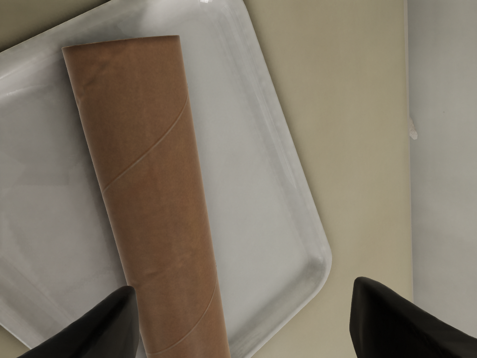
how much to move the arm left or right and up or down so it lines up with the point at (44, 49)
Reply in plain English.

Jog 8.5 cm left and 8.9 cm up.

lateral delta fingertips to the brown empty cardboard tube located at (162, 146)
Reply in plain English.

That's 3.2 cm left.

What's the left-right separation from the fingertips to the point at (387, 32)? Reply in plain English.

About 12.2 cm right.

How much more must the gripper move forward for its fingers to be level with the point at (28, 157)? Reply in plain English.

Something like 6.7 cm.

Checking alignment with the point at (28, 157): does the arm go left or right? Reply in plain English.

Pretty sure it's left.

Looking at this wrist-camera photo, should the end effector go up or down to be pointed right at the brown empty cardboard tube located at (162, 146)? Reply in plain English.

Camera frame says up.

